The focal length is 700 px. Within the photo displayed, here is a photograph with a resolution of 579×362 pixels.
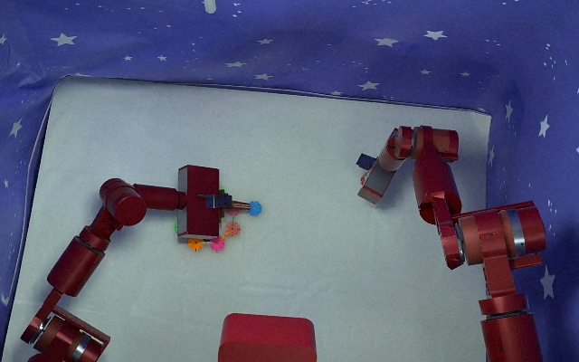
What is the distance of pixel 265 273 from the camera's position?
4.902ft

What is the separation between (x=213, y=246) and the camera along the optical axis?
1483 millimetres

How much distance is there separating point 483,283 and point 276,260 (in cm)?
45.1

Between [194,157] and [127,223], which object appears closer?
[127,223]

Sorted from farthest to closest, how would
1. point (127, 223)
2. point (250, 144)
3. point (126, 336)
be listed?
point (250, 144) → point (126, 336) → point (127, 223)

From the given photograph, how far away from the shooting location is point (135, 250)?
149.1 cm

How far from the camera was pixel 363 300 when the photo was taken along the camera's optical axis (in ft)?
4.897

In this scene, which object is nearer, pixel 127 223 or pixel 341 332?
pixel 127 223

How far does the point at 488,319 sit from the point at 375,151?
65.5 centimetres

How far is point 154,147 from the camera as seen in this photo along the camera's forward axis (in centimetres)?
154.3

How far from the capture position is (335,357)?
4.799ft

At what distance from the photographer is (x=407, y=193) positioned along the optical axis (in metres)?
1.549

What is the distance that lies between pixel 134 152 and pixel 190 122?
140 millimetres

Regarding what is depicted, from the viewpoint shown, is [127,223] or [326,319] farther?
[326,319]

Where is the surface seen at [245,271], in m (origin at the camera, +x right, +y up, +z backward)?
(-0.094, -0.194, -1.493)

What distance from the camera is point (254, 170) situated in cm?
154.3

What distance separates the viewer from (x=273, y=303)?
58.31 inches

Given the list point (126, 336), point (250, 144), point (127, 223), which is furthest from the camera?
point (250, 144)

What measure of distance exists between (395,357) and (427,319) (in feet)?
0.347

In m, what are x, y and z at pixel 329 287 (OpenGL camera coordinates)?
(0.086, -0.227, -1.495)

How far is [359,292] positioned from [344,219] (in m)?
0.161

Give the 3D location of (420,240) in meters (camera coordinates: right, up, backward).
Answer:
(0.286, -0.130, -1.527)

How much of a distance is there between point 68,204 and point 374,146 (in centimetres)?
68.4
